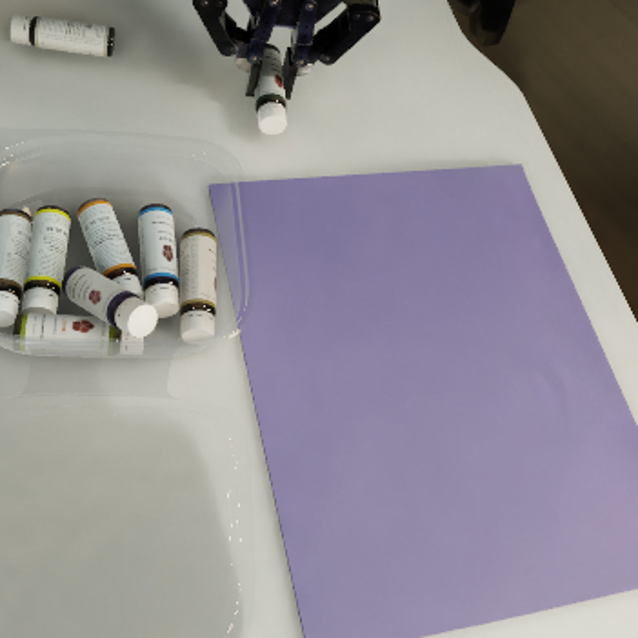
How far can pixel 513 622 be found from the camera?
1.813 feet

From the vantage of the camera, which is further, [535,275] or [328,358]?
[535,275]

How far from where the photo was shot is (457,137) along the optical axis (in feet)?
2.430

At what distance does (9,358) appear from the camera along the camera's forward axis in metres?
0.564

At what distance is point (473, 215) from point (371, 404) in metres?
0.187

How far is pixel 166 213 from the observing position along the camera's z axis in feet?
2.008

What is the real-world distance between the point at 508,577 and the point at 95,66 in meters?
0.474

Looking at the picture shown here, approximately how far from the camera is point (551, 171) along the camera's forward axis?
2.438 ft

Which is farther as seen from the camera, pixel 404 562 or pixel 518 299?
pixel 518 299

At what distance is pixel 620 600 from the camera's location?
1.882ft

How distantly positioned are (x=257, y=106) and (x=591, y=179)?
1278 millimetres

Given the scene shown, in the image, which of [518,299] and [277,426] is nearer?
[277,426]

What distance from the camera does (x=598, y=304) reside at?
2.245 ft

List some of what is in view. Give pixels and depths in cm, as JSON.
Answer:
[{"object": "purple mat", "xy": [473, 431], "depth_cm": 60.6}, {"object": "white bottle", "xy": [9, 279], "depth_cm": 56.0}]

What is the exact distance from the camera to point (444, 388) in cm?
61.7

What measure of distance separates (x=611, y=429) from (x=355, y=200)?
0.789 feet

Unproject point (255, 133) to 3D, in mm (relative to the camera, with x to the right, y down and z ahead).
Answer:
(-50, -145, 697)

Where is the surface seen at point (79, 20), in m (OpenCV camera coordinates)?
(-0.196, -0.244, 0.717)
